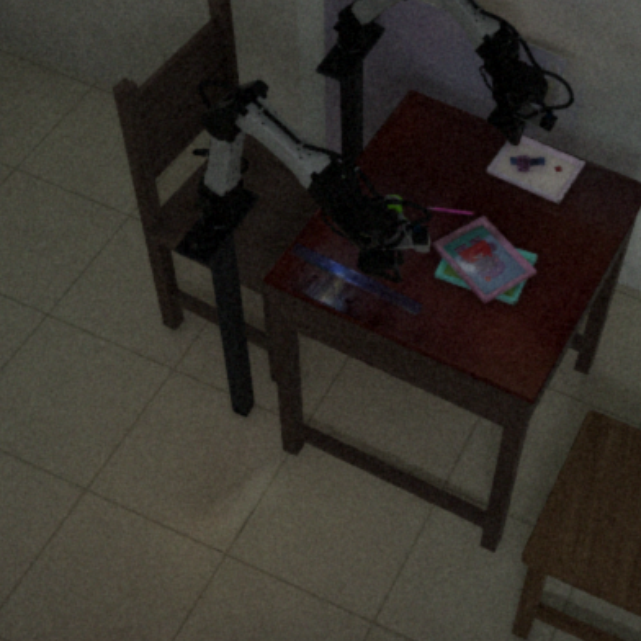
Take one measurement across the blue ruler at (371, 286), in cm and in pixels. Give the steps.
True size: about 31.0 cm
Edges: (293, 247), (420, 310)
Apparent size = sqrt((420 - 293)^2 + (310 - 247)^2) = 142 px
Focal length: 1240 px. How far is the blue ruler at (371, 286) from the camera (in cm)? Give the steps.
Distance = focal length * true size / apparent size = 1240 * 31.0 / 142 = 270.7 cm
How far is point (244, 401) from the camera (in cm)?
317.6
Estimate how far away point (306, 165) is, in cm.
225.1
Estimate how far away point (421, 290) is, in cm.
258.7
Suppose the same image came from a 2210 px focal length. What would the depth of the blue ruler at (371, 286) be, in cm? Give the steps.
Distance = focal length * true size / apparent size = 2210 * 31.0 / 142 = 482.5 cm
